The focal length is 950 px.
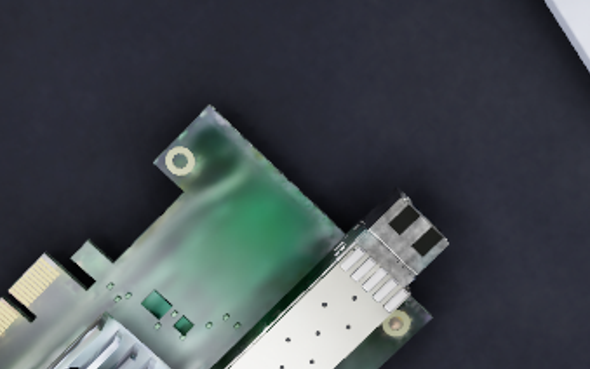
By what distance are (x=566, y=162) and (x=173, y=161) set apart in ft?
0.263

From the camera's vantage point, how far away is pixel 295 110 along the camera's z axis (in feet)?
0.623

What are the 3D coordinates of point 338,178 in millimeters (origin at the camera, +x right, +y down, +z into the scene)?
(9, -1, 193)

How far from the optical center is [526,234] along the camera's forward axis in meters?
0.197

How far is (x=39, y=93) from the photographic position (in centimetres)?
18.7

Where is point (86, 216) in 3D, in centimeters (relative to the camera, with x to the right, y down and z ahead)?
(-4.3, 0.7, 19.3)

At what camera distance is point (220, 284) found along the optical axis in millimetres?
193

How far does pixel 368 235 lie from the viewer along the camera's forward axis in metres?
0.182

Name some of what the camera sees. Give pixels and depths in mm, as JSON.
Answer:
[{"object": "network port card", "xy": [239, 225], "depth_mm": 190}]

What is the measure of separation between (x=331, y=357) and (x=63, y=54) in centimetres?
7.9

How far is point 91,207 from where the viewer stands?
19.3 centimetres

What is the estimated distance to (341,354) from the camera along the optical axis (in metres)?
0.186

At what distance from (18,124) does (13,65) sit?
12 millimetres

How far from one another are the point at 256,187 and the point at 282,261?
0.016 meters

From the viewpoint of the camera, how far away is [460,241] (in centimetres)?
19.7
